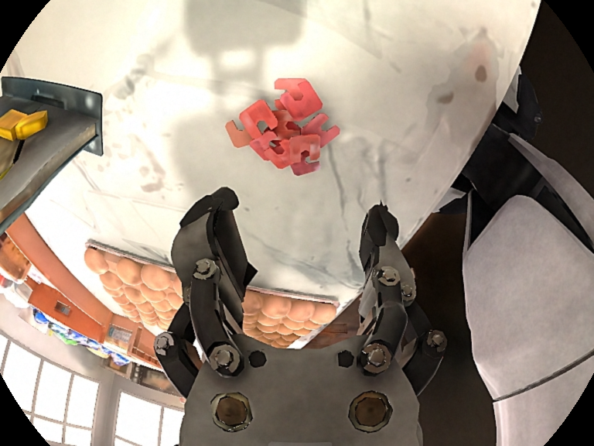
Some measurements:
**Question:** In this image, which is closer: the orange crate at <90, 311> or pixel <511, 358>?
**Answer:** pixel <511, 358>

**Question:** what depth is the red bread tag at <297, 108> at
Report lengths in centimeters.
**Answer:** ~14.2 centimeters

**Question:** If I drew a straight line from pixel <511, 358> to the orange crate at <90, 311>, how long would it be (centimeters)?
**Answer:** ~85.8 centimeters

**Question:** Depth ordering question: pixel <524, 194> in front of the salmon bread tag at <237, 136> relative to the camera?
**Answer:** no

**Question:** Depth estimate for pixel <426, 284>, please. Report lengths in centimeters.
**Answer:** ~109.8 centimeters

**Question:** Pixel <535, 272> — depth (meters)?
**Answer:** ~0.121 meters

